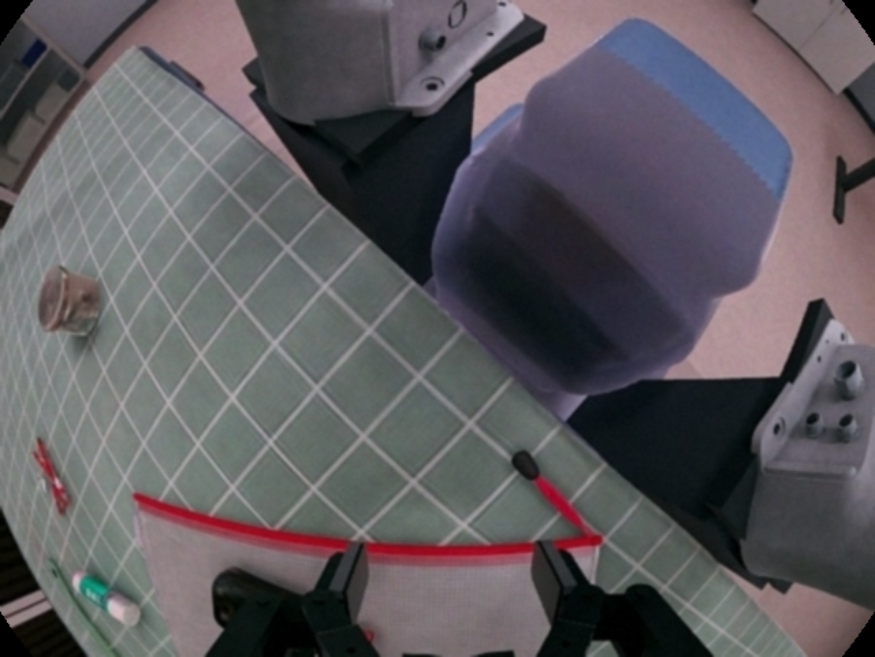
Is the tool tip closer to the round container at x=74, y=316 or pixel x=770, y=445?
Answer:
pixel x=770, y=445
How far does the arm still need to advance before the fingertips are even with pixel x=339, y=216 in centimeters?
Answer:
approx. 7.6 cm
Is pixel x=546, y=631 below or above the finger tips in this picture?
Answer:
below
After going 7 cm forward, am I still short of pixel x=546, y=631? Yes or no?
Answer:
no
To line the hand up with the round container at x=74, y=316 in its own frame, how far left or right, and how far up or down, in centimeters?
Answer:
30.9 cm left; 11.2 cm up
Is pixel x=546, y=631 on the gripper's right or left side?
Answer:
right
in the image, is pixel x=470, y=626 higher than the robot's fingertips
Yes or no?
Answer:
no
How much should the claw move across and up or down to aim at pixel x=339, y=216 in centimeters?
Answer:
6.8 cm left; 17.4 cm up
